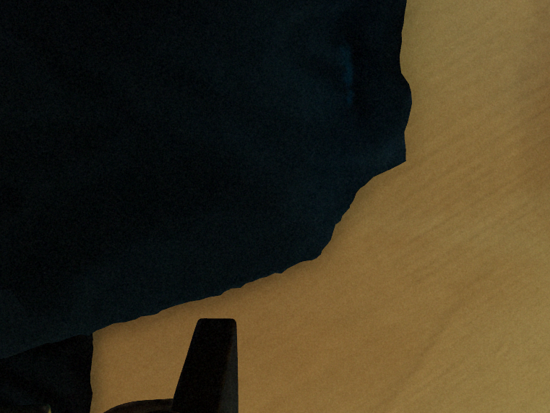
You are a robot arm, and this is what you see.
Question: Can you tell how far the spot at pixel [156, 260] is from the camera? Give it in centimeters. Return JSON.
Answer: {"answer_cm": 31.6}

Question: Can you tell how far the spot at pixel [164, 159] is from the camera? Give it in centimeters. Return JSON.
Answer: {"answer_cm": 30.1}

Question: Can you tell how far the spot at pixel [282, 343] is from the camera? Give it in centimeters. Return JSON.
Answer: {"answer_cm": 36.5}

